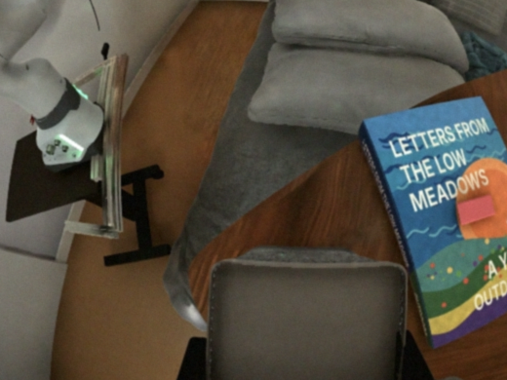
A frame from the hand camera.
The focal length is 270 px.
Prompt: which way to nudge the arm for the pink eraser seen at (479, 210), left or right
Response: right

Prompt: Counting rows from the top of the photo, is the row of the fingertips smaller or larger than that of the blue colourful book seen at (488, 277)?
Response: larger

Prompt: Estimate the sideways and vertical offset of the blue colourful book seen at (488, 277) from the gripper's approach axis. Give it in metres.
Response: right: 0.190 meters; down: 0.055 meters

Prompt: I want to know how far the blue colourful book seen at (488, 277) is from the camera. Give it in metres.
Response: ~0.187 meters

